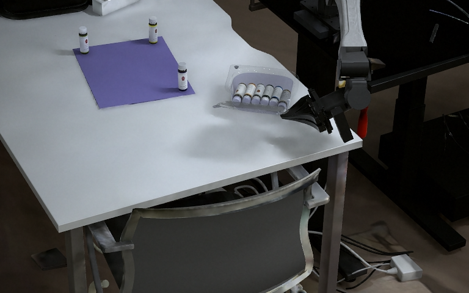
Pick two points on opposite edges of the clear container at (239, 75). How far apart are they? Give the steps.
Real size ≈ 18.5 cm
Opposite edges: (224, 85), (296, 94)
Apparent size = √((296 − 224)² + (94 − 85)²) = 73 px
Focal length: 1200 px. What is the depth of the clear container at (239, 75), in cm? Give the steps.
Depth = focal length × real size / apparent size = 1200 × 18.5 / 73 = 304.1 cm
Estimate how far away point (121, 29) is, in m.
3.45
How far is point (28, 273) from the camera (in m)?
3.68
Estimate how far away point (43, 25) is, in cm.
345.6
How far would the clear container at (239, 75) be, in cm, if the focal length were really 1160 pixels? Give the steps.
Depth = focal length × real size / apparent size = 1160 × 18.5 / 73 = 294.0 cm
